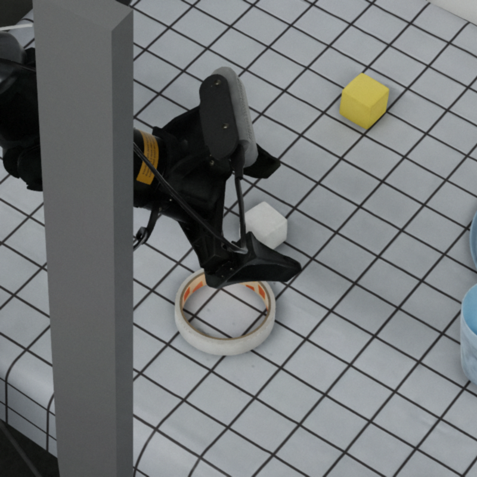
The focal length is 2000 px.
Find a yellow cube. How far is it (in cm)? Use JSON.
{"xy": [362, 91], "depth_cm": 193.4}
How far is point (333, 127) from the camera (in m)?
1.95
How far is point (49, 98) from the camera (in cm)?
111.4
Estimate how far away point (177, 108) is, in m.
1.95
